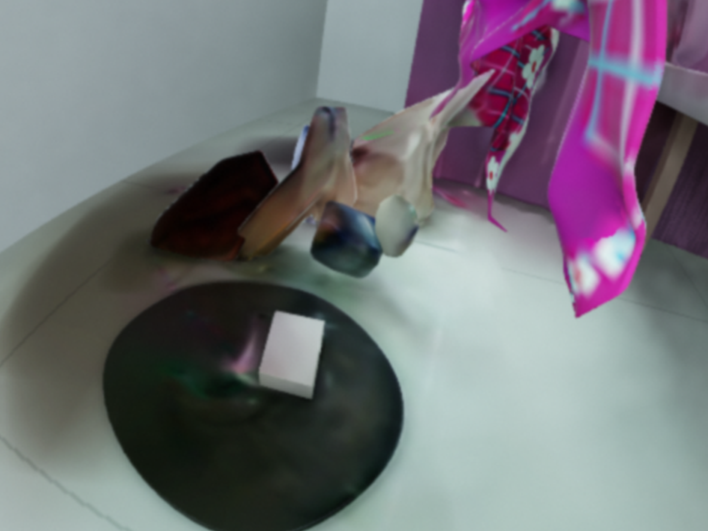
Estimate depth: the white box @ (289,352).
Options: 74.2cm | 44.7cm
Answer:
44.7cm
Give an estimate of the distance between the dark round board @ (302,458) and the white box @ (289,352).
Options: 12.4cm | 39.0cm | 22.0cm
Answer:
12.4cm
Find which of the dark round board @ (302,458) and the dark blue container @ (353,232) lies farther from the camera.
Options: the dark round board | the dark blue container
Answer:
the dark blue container
Can you tell me which is farther away, the spot at (671,503) or the spot at (314,273)?
Options: the spot at (671,503) | the spot at (314,273)
Answer:
the spot at (314,273)
Compute the depth of the spot at (357,27) in camera coordinates.
Options: 286.2cm | 145.4cm | 563.4cm
Answer:
145.4cm
Say whether the spot at (300,212) sits closer to the lens than the spot at (225,483) does.
Options: No | Yes
Answer:
No
which is nearer, the spot at (256,0) or the spot at (136,72)
Options: the spot at (136,72) | the spot at (256,0)
Answer:
the spot at (136,72)
Based on this photo, what's the distance between the dark blue container @ (353,232) and the spot at (136,72)?
Options: 67.9cm | 35.0cm | 255.3cm | 131.7cm
Answer:
67.9cm
